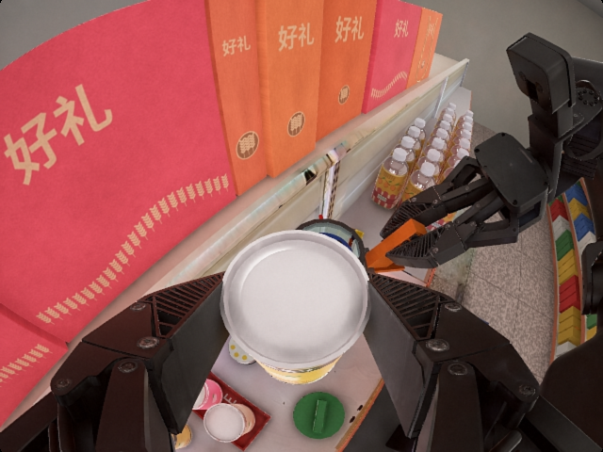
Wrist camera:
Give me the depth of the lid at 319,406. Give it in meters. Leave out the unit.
0.360
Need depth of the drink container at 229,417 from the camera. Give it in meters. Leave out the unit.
0.290
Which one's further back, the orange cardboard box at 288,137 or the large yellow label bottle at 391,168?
large yellow label bottle
